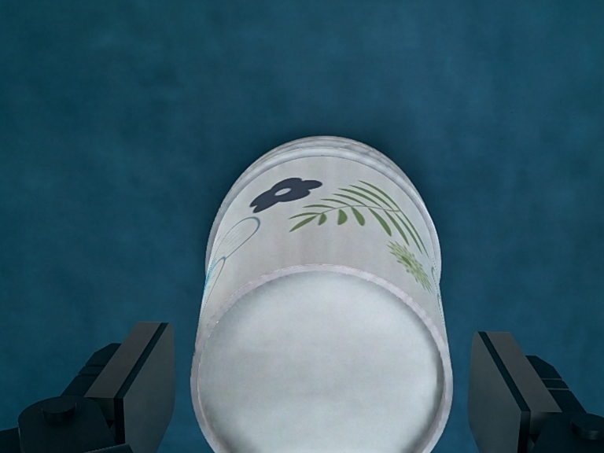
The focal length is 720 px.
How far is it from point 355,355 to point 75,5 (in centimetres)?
14.8

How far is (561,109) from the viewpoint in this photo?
228 millimetres

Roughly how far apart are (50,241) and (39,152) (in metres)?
0.030

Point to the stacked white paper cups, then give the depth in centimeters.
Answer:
(281, 255), 14.3 centimeters

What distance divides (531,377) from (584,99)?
0.426 ft

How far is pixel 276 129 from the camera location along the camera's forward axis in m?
0.232

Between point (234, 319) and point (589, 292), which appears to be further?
point (589, 292)

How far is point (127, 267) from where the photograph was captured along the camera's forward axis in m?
0.246

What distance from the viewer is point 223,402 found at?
0.488 ft

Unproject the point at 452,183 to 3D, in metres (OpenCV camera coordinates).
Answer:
(0.049, -0.014, 0.235)

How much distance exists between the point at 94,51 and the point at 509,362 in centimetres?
16.3

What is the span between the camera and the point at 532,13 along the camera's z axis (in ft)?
0.726

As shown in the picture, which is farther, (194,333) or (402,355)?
(194,333)

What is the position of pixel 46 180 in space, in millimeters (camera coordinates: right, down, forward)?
(-85, -15, 239)

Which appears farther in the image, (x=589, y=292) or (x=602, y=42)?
(x=589, y=292)

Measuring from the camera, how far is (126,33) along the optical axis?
226 millimetres

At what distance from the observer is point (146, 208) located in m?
0.240

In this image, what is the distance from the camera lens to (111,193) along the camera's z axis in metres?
0.239
